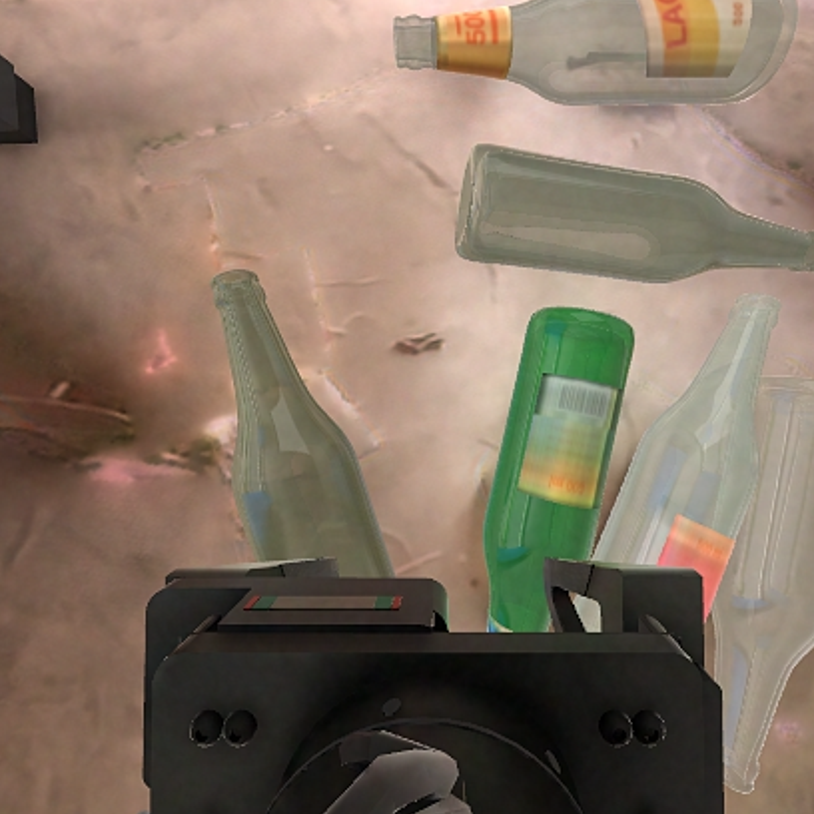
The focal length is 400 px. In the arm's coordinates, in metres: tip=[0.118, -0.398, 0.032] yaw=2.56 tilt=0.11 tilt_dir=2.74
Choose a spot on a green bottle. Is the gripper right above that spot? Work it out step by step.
Green bottle: at (577, 451)
Going straight down, the gripper lands at: (427, 500)
Offset right in the picture: about 0.084 m
Offset up in the picture: about 0.043 m
Picture right, in the arm's axes = (cos(yaw), sin(yaw)) = (cos(2.56), sin(2.56)) = (-0.836, 0.549)
Picture up, in the arm's axes = (-sin(yaw), cos(yaw)) = (-0.549, -0.836)
Move = offset right * picture right + offset up * picture up = 0.084 * (-0.836, 0.549) + 0.043 * (-0.549, -0.836) = (-0.094, 0.010) m
Goal = tip + move = (0.118, -0.398) + (-0.094, 0.010) = (0.024, -0.388) m
Distance to move = sqrt((-0.094)^2 + 0.010^2) = 0.095 m
Lined up (within 0.02 m)? 0.095 >= 0.02, so no
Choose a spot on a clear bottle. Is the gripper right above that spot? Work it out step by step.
Clear bottle: at (711, 22)
Going straight down, the gripper lands at: (427, 500)
Offset right in the picture: about 0.182 m
Offset up in the picture: about 0.320 m
Picture right, in the arm's axes = (cos(yaw), sin(yaw)) = (cos(2.56), sin(2.56)) = (-0.836, 0.549)
Picture up, in the arm's axes = (-sin(yaw), cos(yaw)) = (-0.549, -0.836)
Move = offset right * picture right + offset up * picture up = 0.182 * (-0.836, 0.549) + 0.320 * (-0.549, -0.836) = (-0.328, -0.168) m
Goal = tip + move = (0.118, -0.398) + (-0.328, -0.168) = (-0.210, -0.566) m
Distance to move = sqrt((-0.328)^2 + (-0.168)^2) = 0.369 m
Lined up (within 0.02 m)? 0.369 >= 0.02, so no
